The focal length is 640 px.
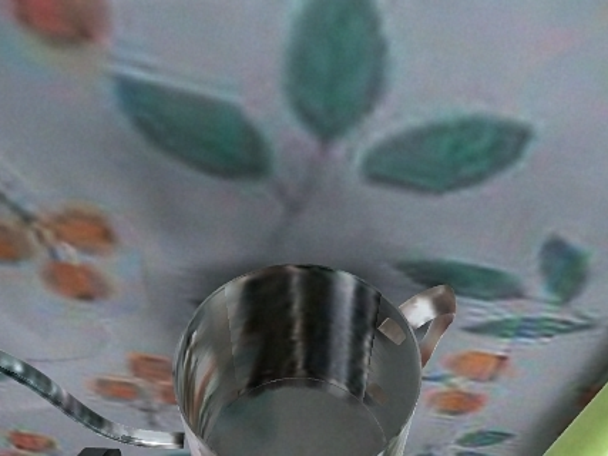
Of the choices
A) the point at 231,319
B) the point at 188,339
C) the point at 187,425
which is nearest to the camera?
the point at 187,425

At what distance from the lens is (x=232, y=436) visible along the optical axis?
0.249m

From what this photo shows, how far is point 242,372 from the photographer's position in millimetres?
250

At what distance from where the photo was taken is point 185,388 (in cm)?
20.6

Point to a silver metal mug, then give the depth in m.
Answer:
(268,392), 0.262 m

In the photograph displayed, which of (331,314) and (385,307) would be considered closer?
(385,307)

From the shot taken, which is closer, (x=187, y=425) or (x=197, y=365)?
(x=187, y=425)

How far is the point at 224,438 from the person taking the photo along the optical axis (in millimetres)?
248

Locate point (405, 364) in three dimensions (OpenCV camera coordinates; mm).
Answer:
(33, 45, 208)

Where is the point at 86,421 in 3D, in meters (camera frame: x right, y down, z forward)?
(-0.071, 0.063, 0.212)

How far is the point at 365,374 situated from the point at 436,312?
2.03 inches

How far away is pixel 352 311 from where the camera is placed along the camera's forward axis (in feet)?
0.734

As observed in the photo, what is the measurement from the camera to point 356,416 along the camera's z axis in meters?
0.254

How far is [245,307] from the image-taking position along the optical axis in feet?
0.729

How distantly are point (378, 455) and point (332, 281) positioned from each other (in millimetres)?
65

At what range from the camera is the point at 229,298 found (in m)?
0.214
